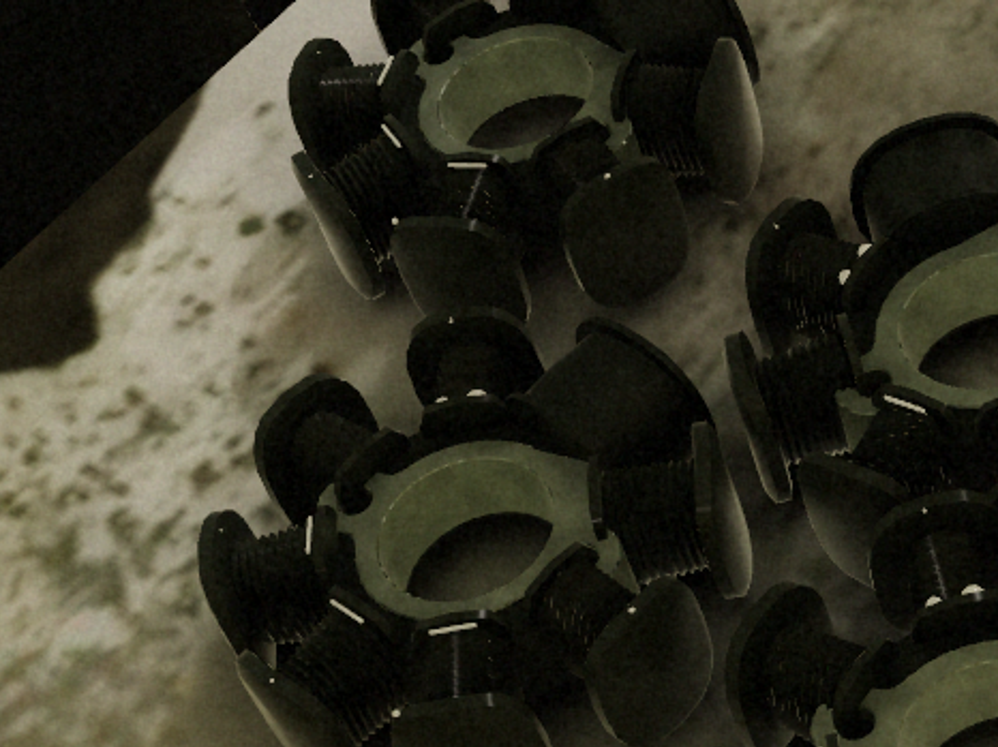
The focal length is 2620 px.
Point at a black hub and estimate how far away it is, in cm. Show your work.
Position in the image: (628, 227)
Edges: (291, 161), (761, 161)
Span in pixels = 761 - 291 = 470 px
True span ≈ 8.3 cm
Depth = focal length * true span / span in pixels = 2620 * 8.3 / 470 = 46.3 cm
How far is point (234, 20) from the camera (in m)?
1.010
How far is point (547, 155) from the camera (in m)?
0.455
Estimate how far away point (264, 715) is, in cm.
41.0
